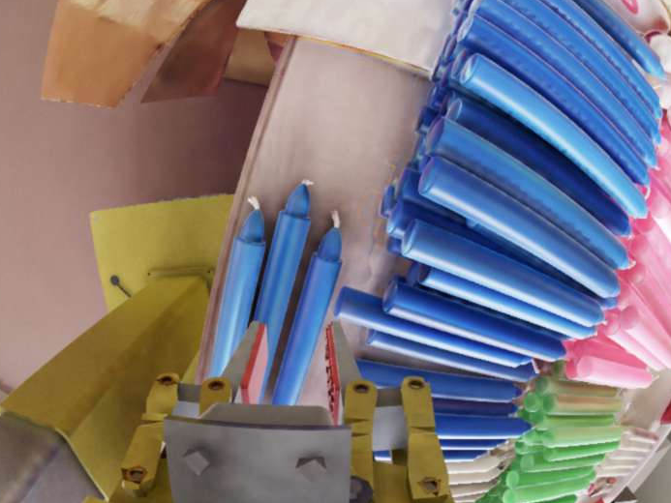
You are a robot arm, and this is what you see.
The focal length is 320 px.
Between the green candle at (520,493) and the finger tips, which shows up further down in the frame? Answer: In the frame, the green candle at (520,493) appears further down.
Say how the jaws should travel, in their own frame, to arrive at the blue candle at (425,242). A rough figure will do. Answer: It needs 7 centimeters right, 5 centimeters up and 2 centimeters forward.
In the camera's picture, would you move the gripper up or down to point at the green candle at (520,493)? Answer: Camera frame says down.
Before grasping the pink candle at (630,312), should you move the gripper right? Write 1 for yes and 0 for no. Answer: 1
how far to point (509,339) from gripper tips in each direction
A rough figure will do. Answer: 16 centimeters right, 3 centimeters down and 4 centimeters forward, relative to the hand.
